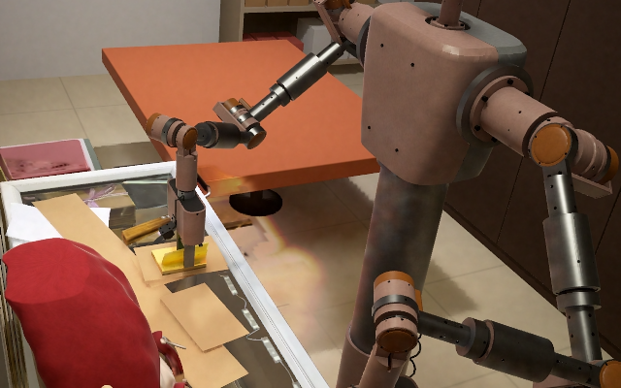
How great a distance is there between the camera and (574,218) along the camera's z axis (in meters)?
1.013

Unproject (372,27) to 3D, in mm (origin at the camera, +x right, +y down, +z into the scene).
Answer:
(128, -346, 1419)

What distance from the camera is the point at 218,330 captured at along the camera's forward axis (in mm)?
1373

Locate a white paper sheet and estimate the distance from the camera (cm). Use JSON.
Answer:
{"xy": [37, 226], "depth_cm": 160.3}

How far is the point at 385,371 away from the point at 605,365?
0.313 metres

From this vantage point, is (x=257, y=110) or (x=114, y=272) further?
(x=257, y=110)

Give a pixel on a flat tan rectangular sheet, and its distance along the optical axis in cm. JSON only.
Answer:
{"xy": [200, 325], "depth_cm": 137.9}

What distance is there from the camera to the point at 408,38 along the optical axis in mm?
1303

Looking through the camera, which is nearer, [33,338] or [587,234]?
[33,338]

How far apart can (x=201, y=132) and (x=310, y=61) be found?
15.23 inches

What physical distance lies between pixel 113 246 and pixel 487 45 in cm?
93.4

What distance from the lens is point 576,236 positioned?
100.4 cm

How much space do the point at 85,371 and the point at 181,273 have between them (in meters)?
0.626

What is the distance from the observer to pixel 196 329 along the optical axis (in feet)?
4.485

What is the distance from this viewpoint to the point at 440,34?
1.289 metres

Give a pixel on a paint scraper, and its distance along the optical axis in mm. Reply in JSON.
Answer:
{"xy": [152, 225], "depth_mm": 1638}

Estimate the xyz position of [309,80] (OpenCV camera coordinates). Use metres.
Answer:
(-0.004, -0.282, 1.686)

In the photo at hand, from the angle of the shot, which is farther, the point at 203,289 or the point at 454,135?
the point at 203,289

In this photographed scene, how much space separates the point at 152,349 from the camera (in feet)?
3.230

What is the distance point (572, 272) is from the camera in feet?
3.242
